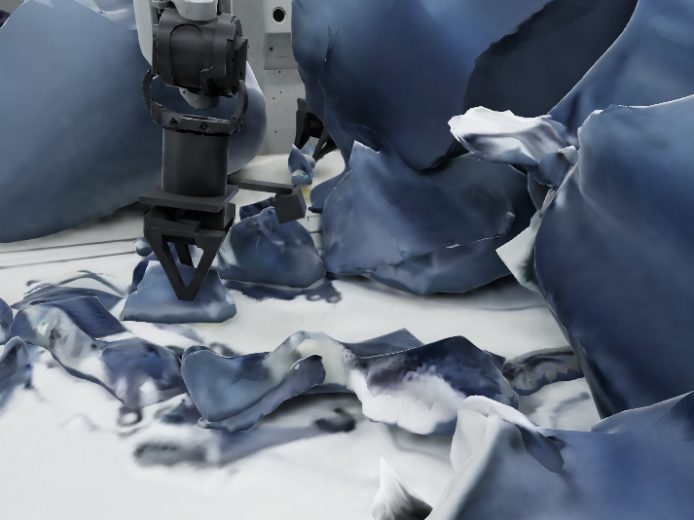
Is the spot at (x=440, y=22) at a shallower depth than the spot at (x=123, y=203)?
Yes

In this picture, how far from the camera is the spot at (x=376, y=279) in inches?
21.8 inches

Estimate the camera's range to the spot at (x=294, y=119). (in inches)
47.5 inches

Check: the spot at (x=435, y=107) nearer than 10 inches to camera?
No

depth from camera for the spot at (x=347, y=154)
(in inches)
26.9 inches

